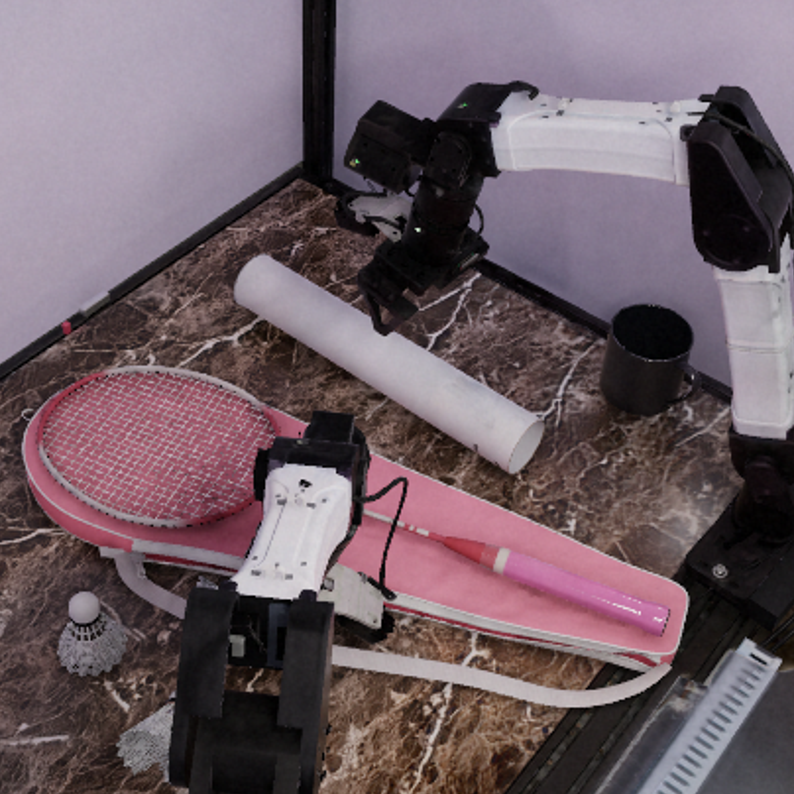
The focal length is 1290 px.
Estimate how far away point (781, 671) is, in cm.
122.9
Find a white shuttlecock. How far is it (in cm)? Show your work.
Position in the image: (83, 606)
Edges: (64, 628), (125, 644)
Apparent span = sqrt((125 - 64)**2 + (644 - 628)**2) = 63 px
Real span ~ 5.9 cm
Distance = focal length * real span / apparent span = 1290 * 5.9 / 63 = 120.8 cm
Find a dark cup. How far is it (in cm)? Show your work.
Position in the image: (639, 335)
Edges: (644, 416), (662, 306)
Apparent span = sqrt((662 - 644)**2 + (416 - 306)**2) = 111 px
Real span ~ 12.3 cm
Distance = focal length * real span / apparent span = 1290 * 12.3 / 111 = 142.9 cm
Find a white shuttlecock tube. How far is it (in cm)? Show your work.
Position in the image: (403, 370)
Edges: (239, 275), (534, 451)
Apparent span = sqrt((534 - 239)**2 + (451 - 275)**2) = 344 px
Real span ~ 39.2 cm
Distance = focal length * real span / apparent span = 1290 * 39.2 / 344 = 147.0 cm
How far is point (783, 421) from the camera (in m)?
1.164
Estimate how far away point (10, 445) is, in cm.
135.3
